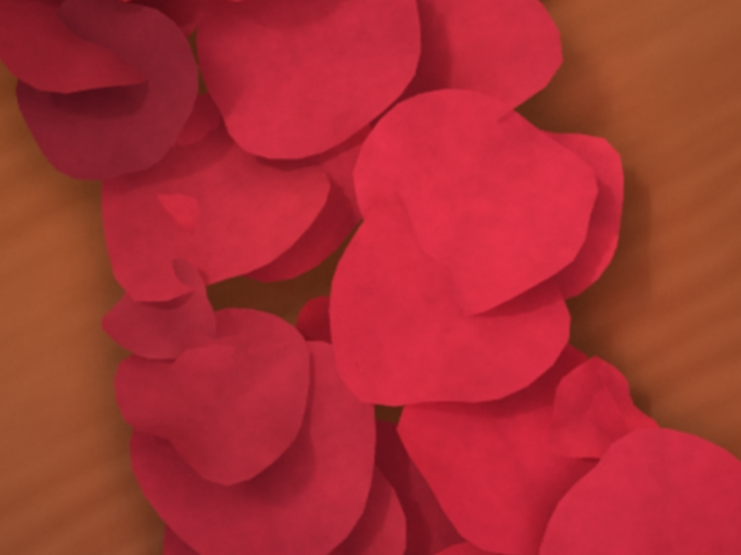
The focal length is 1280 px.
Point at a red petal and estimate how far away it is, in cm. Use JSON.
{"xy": [473, 363], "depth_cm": 21.2}
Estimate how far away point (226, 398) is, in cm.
21.2
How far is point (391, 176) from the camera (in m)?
0.220
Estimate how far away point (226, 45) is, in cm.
22.9
